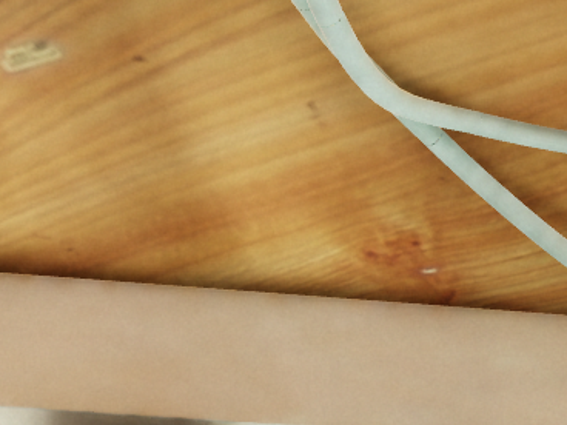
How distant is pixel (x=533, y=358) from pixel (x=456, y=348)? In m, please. Straight line: 0.014 m.
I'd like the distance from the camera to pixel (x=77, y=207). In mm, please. About 174 mm.
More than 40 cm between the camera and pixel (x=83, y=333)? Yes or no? No.
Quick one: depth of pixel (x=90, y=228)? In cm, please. Pixel (x=90, y=228) sits about 17.8 cm away.
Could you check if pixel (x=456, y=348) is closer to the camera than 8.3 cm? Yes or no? No.
